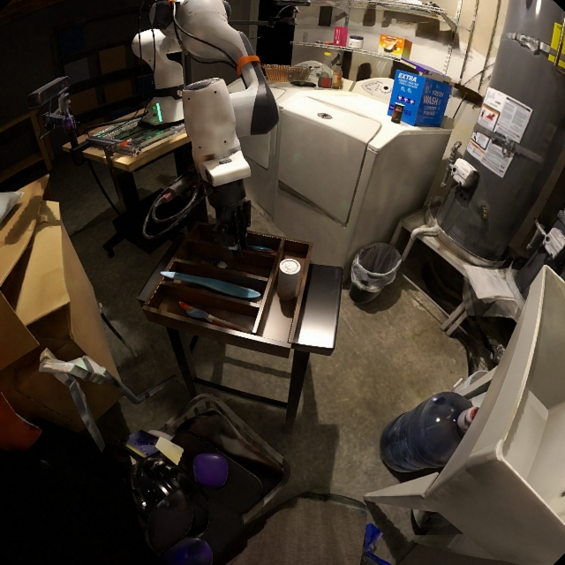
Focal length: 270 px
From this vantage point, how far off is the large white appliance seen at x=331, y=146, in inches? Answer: About 42.3 inches.
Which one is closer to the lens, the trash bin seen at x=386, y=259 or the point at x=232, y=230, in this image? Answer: The point at x=232, y=230.
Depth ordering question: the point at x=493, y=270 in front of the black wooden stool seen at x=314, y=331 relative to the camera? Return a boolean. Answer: False
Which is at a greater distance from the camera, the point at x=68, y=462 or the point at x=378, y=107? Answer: The point at x=378, y=107.
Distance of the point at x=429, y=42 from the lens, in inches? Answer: About 41.2 inches.
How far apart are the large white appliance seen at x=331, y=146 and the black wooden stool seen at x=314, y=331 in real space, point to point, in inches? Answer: About 35.2 inches.
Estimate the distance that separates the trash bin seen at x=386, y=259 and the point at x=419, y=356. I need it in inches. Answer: About 22.6 inches.
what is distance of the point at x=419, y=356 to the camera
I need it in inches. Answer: About 49.7 inches.
